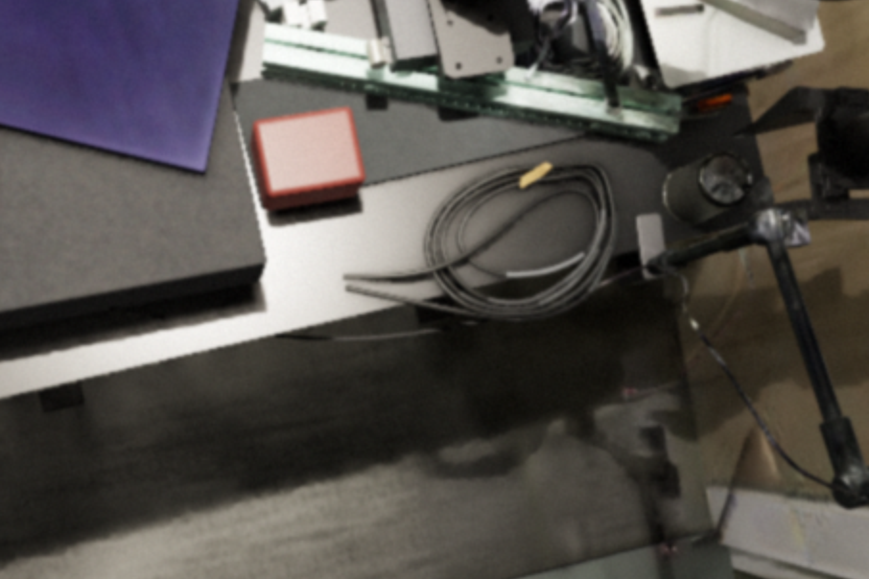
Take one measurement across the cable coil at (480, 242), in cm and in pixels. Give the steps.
Physical size ≈ 14.5 cm
Opposite edges: (477, 178), (484, 317)
Size in pixels = √((484 − 477)² + (317 − 178)²) = 139 px
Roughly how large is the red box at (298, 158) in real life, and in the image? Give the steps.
Physical size ≈ 10.0 cm
Opposite edges: (255, 166), (360, 149)
Size in pixels = √((360 − 255)² + (166 − 149)²) = 106 px
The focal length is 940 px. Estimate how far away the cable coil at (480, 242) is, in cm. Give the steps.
Distance = focal length × physical size ÷ size in pixels = 940 × 14.5 ÷ 139 = 98.1 cm
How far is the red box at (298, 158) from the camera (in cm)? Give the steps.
Distance = focal length × physical size ÷ size in pixels = 940 × 10.0 ÷ 106 = 88.7 cm
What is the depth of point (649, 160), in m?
1.028
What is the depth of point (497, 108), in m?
0.968
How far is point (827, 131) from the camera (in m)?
0.862
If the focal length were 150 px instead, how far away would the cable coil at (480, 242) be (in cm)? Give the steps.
Distance = focal length × physical size ÷ size in pixels = 150 × 14.5 ÷ 139 = 15.6 cm
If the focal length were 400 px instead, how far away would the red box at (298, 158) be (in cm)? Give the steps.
Distance = focal length × physical size ÷ size in pixels = 400 × 10.0 ÷ 106 = 37.7 cm
